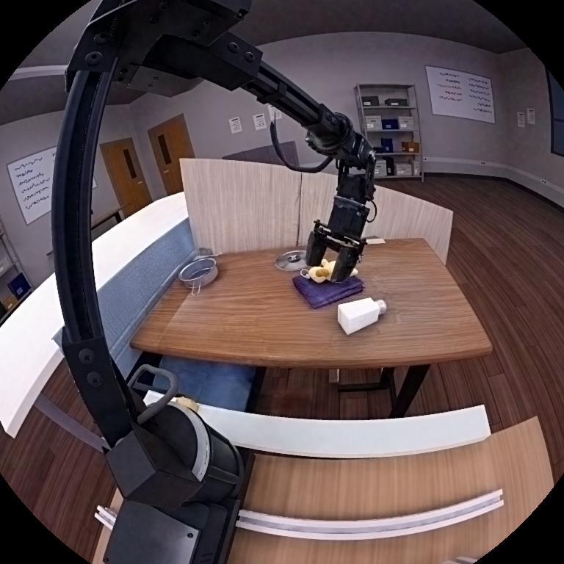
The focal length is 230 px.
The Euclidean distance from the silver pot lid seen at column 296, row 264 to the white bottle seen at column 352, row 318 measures 232 millimeters.
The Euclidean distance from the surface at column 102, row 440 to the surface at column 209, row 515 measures 820 millimeters.
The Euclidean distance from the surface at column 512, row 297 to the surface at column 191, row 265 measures 1824 millimeters.
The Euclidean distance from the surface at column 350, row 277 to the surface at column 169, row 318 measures 372 millimeters.
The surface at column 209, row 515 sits 109 millimeters from the camera.
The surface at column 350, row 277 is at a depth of 423 millimeters.
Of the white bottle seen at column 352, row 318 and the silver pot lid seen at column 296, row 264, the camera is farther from the silver pot lid.
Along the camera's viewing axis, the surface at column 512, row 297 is 1016 millimeters out.
